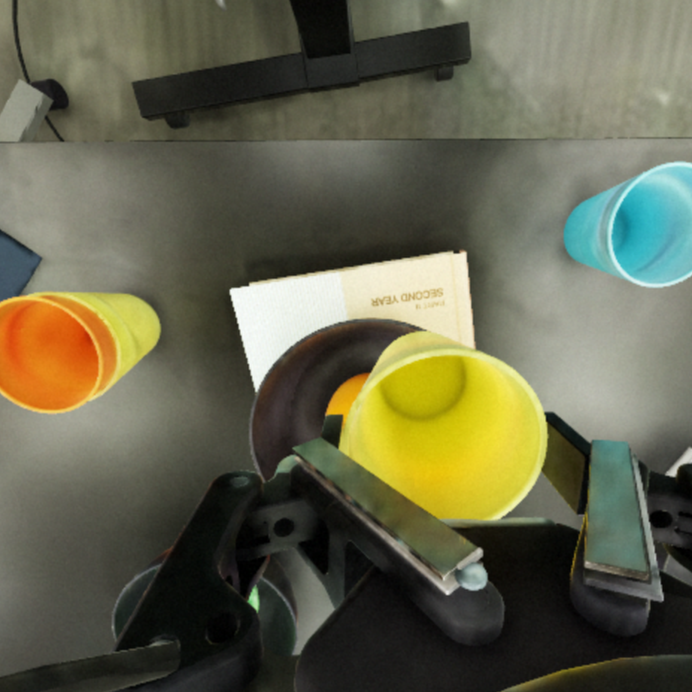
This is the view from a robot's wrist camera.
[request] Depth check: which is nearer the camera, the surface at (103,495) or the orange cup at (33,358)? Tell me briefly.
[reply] The orange cup at (33,358), by the look of it.
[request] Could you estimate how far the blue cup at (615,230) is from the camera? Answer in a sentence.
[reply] I'd estimate 324 mm.
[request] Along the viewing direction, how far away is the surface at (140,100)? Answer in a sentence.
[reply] I'd estimate 908 mm.
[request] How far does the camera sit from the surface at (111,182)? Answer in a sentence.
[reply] It's 339 mm away.
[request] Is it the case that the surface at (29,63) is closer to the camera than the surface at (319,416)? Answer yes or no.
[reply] no
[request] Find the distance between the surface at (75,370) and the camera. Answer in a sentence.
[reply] The surface at (75,370) sits about 325 mm away.
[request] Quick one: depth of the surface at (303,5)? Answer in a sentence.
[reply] It's 677 mm away.
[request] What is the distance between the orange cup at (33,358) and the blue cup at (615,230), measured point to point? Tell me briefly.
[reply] Roughly 468 mm.
